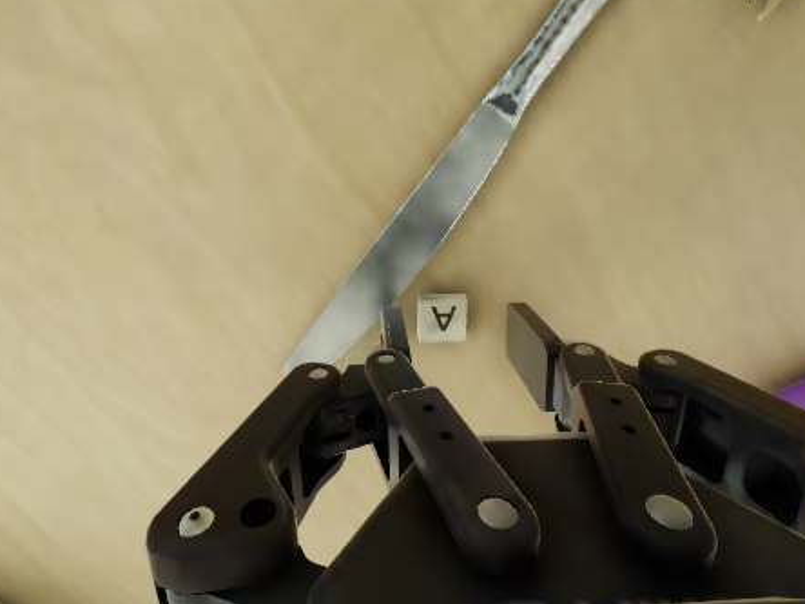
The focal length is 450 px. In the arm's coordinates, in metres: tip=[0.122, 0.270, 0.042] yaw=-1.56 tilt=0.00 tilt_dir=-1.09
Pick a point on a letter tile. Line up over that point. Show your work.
Letter tile: at (448, 327)
Where the gripper would land: (448, 320)
Gap right in the picture ≈ 0.000 m
Gap up in the picture ≈ -0.003 m
Picture right, in the arm's axes = (cos(yaw), sin(yaw)) = (cos(-1.56), sin(-1.56)) = (0.011, -1.000)
Picture up, in the arm's axes = (-sin(yaw), cos(yaw)) = (1.000, 0.011)
Move = gap right × picture right + gap up × picture up = 0.000 × (0.011, -1.000) + (-0.003) × (1.000, 0.011) = (-0.003, 0.000) m
Goal = tip + move = (0.122, 0.270) + (-0.003, 0.000) = (0.119, 0.270) m
Length of the move = √((-0.003)² + 0.000²) = 0.003 m
Lined up already (within 0.02 m)? 0.003 < 0.02, so yes
